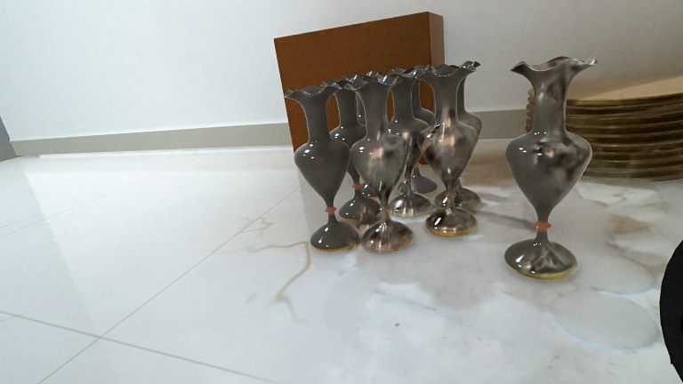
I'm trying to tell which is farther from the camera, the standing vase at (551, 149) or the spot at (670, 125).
The spot at (670, 125)
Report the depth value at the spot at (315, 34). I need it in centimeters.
About 91.1 cm
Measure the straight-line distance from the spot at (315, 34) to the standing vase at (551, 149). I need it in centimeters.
About 68.6 cm
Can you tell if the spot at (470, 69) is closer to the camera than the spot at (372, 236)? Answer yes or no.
Yes
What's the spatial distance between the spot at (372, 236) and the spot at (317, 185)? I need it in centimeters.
About 11.5 cm
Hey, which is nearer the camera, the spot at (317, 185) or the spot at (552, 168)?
The spot at (552, 168)
